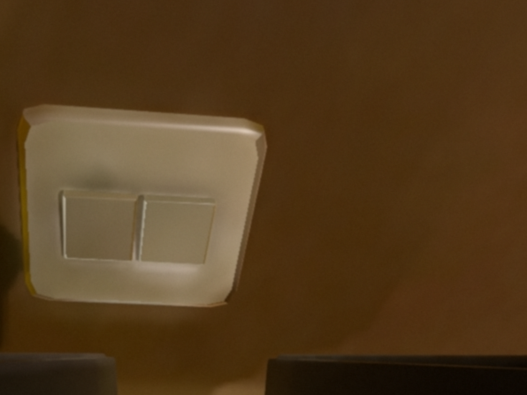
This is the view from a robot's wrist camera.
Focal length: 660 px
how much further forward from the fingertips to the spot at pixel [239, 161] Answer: I'd say 14.6 centimeters.
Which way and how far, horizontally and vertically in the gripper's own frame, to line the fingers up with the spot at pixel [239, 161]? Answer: To line the gripper up with the spot at pixel [239, 161] in its own frame, it should move 1.9 centimeters to the right and 3.7 centimeters down.
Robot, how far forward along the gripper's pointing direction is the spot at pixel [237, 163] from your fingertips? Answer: Estimated 14.6 centimeters.
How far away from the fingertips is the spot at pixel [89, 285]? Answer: About 18.1 centimeters from the spot at pixel [89, 285].
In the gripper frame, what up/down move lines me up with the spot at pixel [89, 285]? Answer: The TCP, moving up or down in gripper coordinates to center on the spot at pixel [89, 285], needs to go 9.4 centimeters down.
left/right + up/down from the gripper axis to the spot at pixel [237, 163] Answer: It's 1.8 centimeters to the right and 3.8 centimeters down in the gripper's frame.
